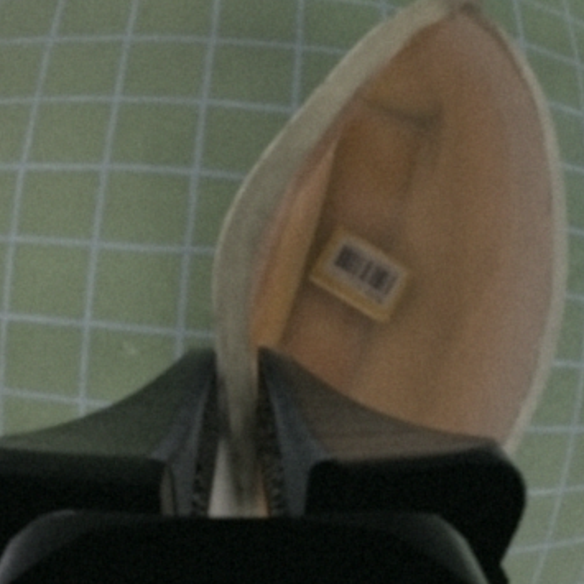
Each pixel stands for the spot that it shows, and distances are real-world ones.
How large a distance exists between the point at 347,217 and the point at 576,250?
6.42 inches

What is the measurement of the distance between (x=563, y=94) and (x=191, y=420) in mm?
311

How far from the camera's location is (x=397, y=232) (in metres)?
0.193

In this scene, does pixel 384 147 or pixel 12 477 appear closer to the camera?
pixel 12 477

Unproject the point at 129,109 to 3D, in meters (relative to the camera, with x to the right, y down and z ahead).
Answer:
(-0.083, -0.097, 0.224)

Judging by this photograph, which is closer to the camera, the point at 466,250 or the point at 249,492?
the point at 249,492

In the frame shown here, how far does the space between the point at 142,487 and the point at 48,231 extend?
0.726ft

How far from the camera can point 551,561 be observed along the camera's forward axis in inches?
9.77

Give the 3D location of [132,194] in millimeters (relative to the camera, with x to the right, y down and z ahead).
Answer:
(-79, -49, 224)

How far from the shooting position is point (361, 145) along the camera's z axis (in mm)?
195

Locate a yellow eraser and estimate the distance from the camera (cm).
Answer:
(357, 277), 17.0 cm

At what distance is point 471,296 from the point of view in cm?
15.8

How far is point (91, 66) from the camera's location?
22.2cm

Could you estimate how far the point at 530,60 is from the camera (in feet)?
0.834

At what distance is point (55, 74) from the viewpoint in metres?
0.220

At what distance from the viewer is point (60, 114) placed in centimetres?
22.0

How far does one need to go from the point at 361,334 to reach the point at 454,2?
0.419 feet

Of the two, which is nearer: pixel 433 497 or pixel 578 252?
pixel 433 497
